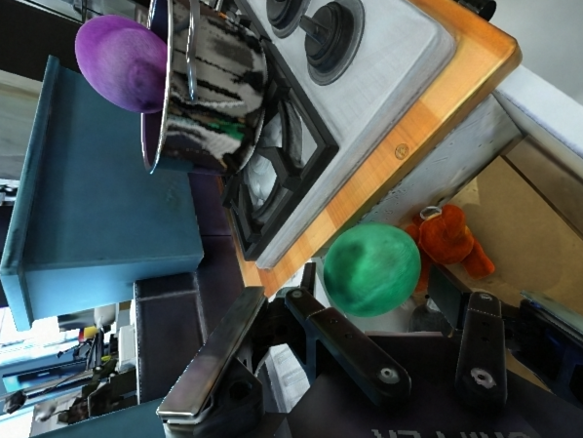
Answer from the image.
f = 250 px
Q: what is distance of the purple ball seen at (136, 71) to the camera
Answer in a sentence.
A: The distance between the lens and the purple ball seen at (136, 71) is 19.0 cm.
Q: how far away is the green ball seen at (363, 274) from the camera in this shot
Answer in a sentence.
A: Seen from the camera, the green ball seen at (363, 274) lies at a depth of 13.0 cm.
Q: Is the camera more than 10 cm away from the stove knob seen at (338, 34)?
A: Yes.
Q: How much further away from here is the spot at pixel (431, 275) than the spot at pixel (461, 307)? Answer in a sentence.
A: The extra depth of the spot at pixel (431, 275) over the spot at pixel (461, 307) is 3.3 cm.
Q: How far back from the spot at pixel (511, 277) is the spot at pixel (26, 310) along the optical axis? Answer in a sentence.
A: The difference in camera distance, the spot at pixel (26, 310) minus the spot at pixel (511, 277), is 5.8 cm.
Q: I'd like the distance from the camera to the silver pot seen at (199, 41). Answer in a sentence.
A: In camera coordinates, the silver pot seen at (199, 41) has a depth of 15.4 cm.
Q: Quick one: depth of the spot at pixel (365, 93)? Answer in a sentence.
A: The z-distance from the camera to the spot at pixel (365, 93) is 13.6 cm.
